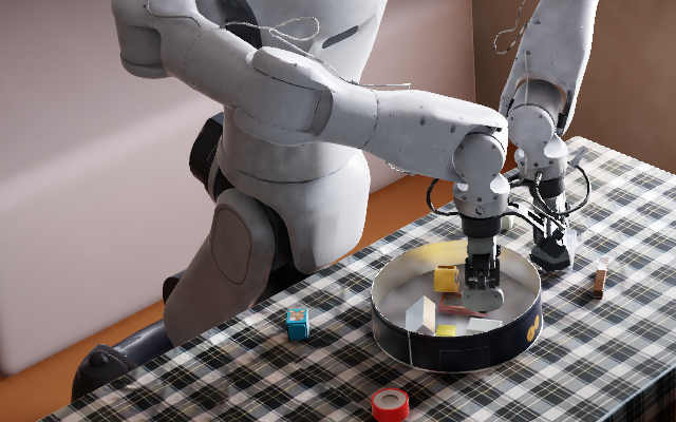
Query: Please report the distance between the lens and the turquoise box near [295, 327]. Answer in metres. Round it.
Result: 2.5 m
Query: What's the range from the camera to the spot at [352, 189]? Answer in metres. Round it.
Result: 2.6 m
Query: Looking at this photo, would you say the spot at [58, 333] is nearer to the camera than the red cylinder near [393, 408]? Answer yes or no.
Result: No
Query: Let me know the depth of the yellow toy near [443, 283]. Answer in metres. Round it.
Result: 2.5 m
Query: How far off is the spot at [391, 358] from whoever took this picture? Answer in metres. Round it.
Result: 2.4 m
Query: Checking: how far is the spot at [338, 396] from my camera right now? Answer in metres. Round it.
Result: 2.3 m
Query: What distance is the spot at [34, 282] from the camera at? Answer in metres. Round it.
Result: 3.7 m
